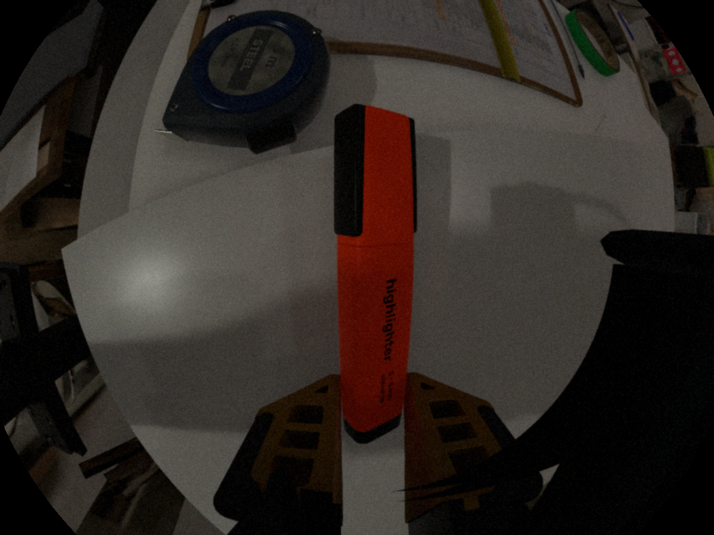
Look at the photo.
[request] With the point at (247, 529) as zero, what's the depth of the ballpoint pen seen at (578, 64)?
[reply] Roughly 4.4 inches farther from the camera.
[request] Tell me the distance between the ballpoint pen seen at (578, 64) and the point at (164, 303).
[reply] roughly 15.3 inches
[request] what is distance between the yellow tube seen at (490, 10) and the tape measure seen at (276, 91)
[reply] I'd say 7.7 inches.
